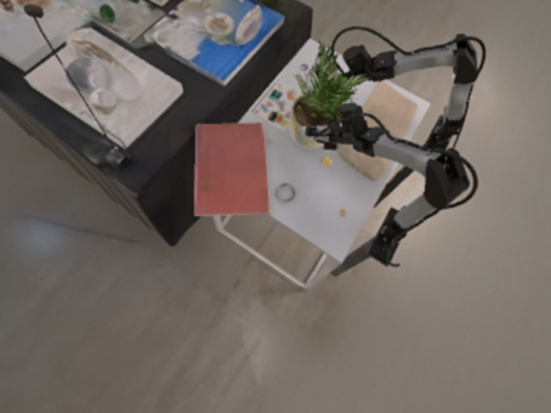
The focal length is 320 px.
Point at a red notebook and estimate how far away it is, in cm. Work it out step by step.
Position in the image: (231, 164)
Edge pixels: (195, 170), (266, 168)
Span in pixels = √((266 - 195)² + (170 - 168)²) = 71 px
True span ≈ 25.9 cm
Distance from the camera = focal length × true span / span in pixels = 320 × 25.9 / 71 = 116.7 cm
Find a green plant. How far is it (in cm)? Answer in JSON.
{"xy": [312, 112], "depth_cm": 117.5}
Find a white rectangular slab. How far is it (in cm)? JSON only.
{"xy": [96, 67], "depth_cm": 113.4}
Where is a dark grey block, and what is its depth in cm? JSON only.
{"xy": [117, 153], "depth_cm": 116.4}
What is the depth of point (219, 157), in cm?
120.2
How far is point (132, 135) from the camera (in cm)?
121.7
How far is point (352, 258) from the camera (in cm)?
148.4
